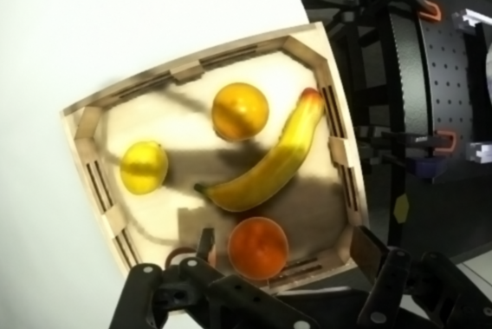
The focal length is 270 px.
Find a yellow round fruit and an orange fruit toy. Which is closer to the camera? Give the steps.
Yellow round fruit: pixel (248, 108), depth ≈ 24.6 cm
Orange fruit toy: pixel (247, 253), depth ≈ 27.4 cm
Compare the depths: 24.6 < 27.4
Closer to the camera: yellow round fruit
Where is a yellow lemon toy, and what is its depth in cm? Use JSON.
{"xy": [140, 175], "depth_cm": 26.7}
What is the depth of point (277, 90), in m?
0.294
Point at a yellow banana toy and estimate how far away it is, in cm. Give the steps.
Position in the image: (289, 154)
Endpoints: (216, 204), (323, 112)
Size in the image = √((323 - 216)² + (204 - 112)²) = 141 px
Physical size ≈ 15.5 cm
Distance from the camera = focal length · physical size / size in the image = 270 · 15.5 / 141 = 29.7 cm
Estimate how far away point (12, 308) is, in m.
0.392
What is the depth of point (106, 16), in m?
0.273
